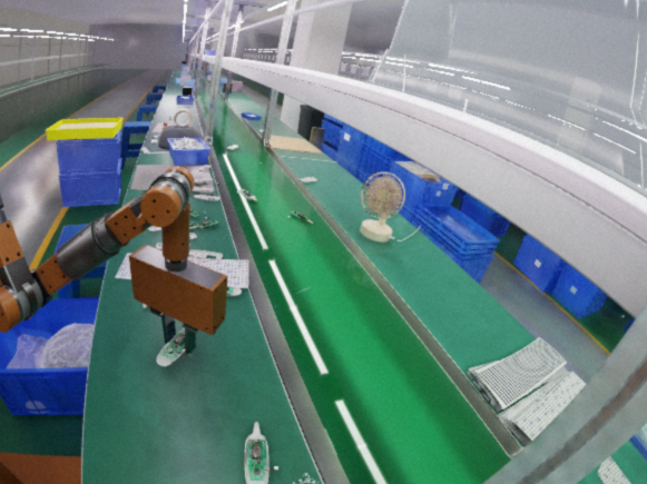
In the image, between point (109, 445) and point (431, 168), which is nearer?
point (431, 168)

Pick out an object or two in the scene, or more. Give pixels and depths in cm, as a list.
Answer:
- tan rectangular sheet (280, 139): 219.6 cm
- white housing (167, 353): 53.1 cm
- blue bin (184, 157): 144.0 cm
- cream desk fan (380, 190): 109.8 cm

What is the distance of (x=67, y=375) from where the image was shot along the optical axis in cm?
91.1

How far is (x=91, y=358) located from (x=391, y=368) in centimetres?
58.1

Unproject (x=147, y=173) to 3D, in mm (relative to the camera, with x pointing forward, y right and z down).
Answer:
(1308, -731, -291)

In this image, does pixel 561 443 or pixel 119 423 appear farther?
pixel 119 423

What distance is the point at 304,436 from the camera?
0.496 metres

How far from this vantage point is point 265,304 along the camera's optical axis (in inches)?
30.23

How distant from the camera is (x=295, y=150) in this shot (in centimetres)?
203.0

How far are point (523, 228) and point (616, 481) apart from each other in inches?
29.04

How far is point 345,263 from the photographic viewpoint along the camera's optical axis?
997mm

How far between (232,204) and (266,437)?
2.859 ft

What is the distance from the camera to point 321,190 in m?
1.491

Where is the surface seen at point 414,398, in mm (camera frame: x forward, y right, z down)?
(604, 176, 298)

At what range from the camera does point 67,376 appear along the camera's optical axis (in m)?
0.908

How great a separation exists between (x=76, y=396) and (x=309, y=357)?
1.012 meters

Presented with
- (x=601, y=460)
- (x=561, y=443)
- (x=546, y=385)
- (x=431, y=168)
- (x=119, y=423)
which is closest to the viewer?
(x=601, y=460)

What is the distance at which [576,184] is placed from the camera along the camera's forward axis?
17.5 centimetres
